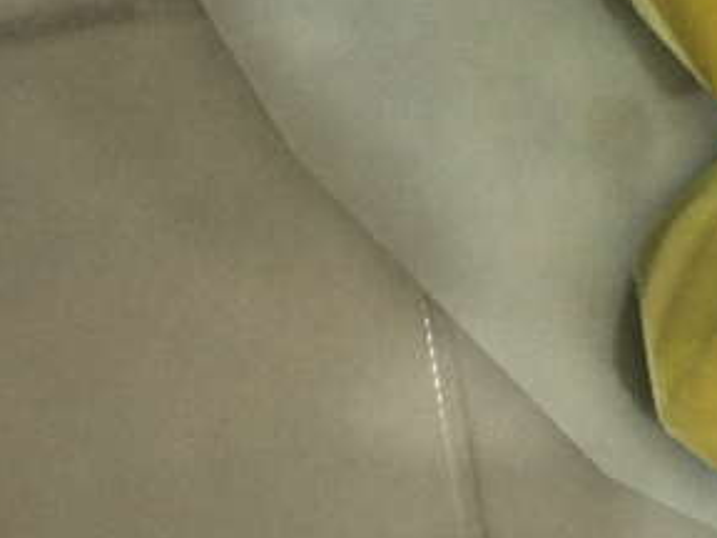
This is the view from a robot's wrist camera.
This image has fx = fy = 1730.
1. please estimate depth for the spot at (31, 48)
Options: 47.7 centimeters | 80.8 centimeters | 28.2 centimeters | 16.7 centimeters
28.2 centimeters
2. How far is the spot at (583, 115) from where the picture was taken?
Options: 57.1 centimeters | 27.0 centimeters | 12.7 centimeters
27.0 centimeters
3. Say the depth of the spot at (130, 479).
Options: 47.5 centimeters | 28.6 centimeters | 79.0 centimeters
28.6 centimeters
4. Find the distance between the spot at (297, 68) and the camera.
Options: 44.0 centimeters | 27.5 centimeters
27.5 centimeters
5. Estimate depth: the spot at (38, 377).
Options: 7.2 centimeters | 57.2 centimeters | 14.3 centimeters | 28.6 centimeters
28.6 centimeters
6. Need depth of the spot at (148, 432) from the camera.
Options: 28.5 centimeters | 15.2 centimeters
28.5 centimeters
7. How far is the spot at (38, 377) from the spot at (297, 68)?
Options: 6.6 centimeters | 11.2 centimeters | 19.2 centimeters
6.6 centimeters
